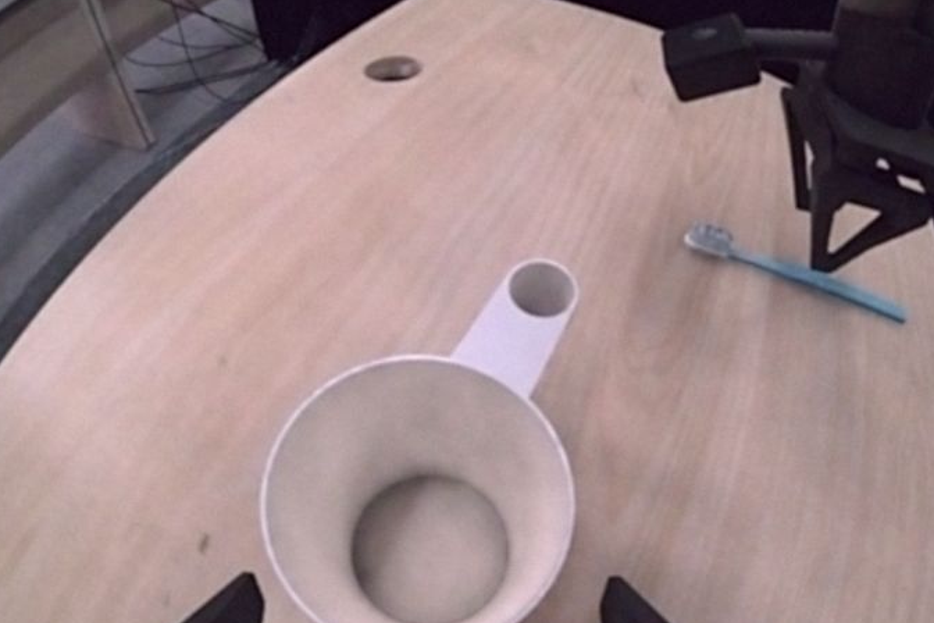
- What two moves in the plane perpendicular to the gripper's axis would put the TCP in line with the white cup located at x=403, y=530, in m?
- 0.014 metres left and 0.045 metres down.
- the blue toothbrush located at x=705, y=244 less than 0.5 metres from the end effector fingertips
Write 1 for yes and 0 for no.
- 1
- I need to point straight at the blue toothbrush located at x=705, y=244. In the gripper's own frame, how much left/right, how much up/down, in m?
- 0.157 metres right and 0.049 metres up.
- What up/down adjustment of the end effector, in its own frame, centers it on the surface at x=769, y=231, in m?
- 0.056 metres up.
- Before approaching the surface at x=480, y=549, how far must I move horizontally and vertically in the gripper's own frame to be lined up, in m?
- 0.017 metres right and 0.050 metres down.
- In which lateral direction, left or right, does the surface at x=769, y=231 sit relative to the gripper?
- Right.
